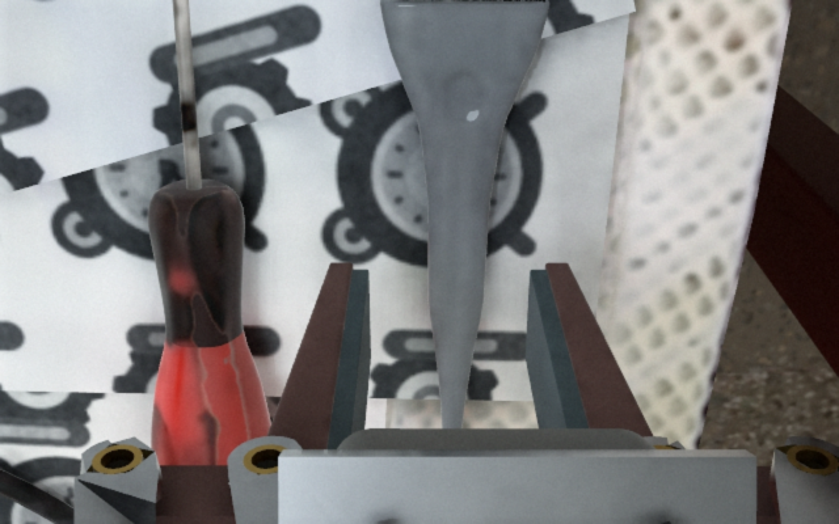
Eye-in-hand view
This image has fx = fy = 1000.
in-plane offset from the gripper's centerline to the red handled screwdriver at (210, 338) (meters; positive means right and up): [-0.05, -0.02]
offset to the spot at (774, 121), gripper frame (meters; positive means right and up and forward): [+0.18, -0.07, +0.34]
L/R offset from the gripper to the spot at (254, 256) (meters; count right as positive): -0.04
